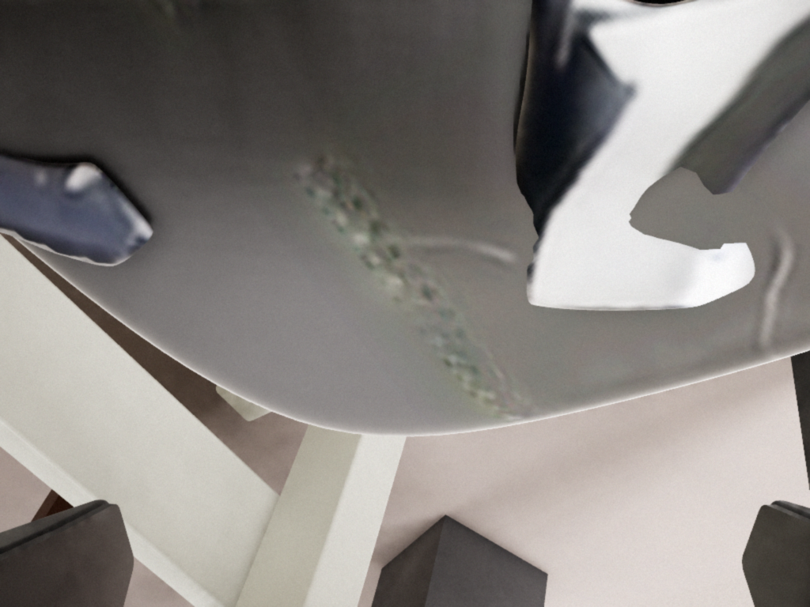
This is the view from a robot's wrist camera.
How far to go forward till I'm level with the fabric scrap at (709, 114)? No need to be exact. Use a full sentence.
The gripper's remaining advance to be level with the fabric scrap at (709, 114) is 10 cm.
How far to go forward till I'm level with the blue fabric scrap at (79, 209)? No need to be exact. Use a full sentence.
The gripper's remaining advance to be level with the blue fabric scrap at (79, 209) is 12 cm.
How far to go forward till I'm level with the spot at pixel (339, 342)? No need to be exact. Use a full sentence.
The gripper's remaining advance to be level with the spot at pixel (339, 342) is 12 cm.
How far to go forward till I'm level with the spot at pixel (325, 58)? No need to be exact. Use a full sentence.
The gripper's remaining advance to be level with the spot at pixel (325, 58) is 12 cm.
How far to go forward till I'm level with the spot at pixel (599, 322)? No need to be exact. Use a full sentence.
The gripper's remaining advance to be level with the spot at pixel (599, 322) is 10 cm.
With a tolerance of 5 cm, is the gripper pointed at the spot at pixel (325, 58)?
yes
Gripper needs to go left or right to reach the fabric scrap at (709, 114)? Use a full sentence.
From the hand's current position, the fabric scrap at (709, 114) is to the right.
